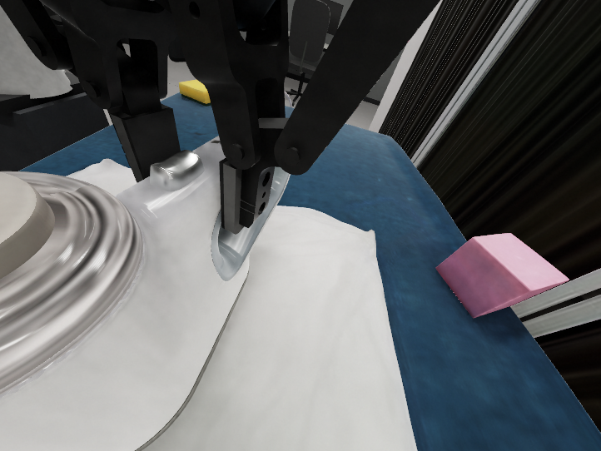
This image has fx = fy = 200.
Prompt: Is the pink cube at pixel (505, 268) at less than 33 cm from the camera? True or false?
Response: True

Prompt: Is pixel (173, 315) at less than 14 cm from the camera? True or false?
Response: True

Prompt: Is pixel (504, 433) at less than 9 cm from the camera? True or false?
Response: False

